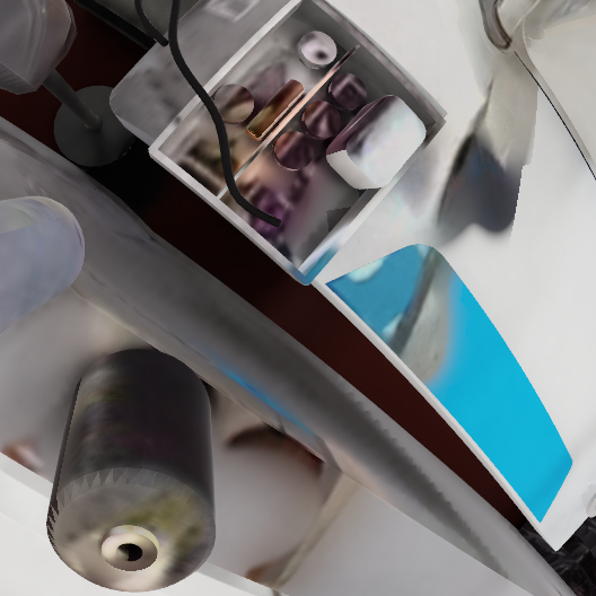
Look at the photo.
I wonder if the small rounded block at [374, 165] is further away from the camera than the black thread cone at [156, 511].
Answer: Yes.
I wonder if pixel [199, 394] is further away from the camera than pixel [551, 54].
Answer: No.
I wonder if pixel [167, 535] is further away from the camera than pixel [26, 55].
Answer: No.
